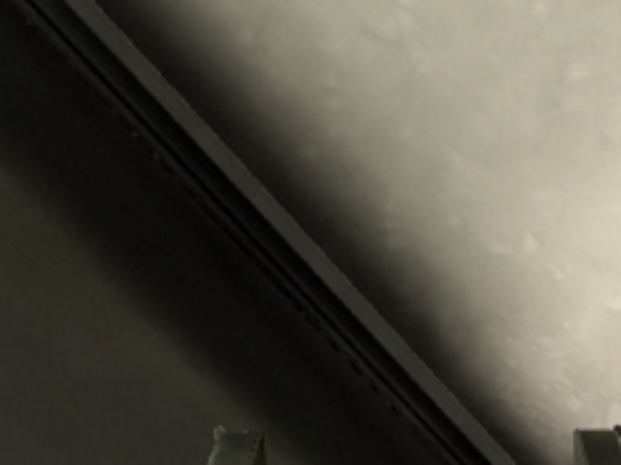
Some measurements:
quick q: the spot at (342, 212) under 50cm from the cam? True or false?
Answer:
True.
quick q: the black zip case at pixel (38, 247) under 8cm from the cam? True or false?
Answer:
False.
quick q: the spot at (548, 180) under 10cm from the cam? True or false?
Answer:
False.
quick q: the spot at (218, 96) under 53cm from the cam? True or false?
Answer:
True.
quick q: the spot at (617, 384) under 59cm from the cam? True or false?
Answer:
True.
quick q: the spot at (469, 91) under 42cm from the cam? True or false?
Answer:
True.
